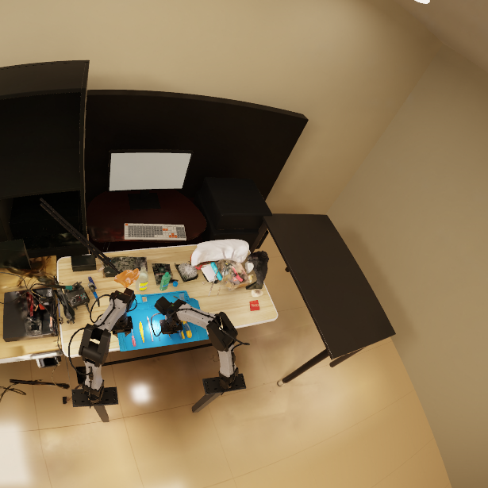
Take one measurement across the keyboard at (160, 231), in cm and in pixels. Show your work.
True size: about 40.4 cm
Opposite edges: (124, 231), (185, 232)
Size in the image = sqrt((185 - 124)^2 + (232 - 231)^2) = 61 px
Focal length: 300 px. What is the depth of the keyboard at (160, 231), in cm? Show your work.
Depth = focal length * true size / size in the image = 300 * 40.4 / 61 = 198.7 cm
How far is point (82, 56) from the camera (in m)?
1.302
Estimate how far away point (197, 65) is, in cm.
163.7
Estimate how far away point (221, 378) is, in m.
1.315
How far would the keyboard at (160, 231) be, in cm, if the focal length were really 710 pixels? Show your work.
Depth = focal length * true size / size in the image = 710 * 40.4 / 61 = 470.2 cm
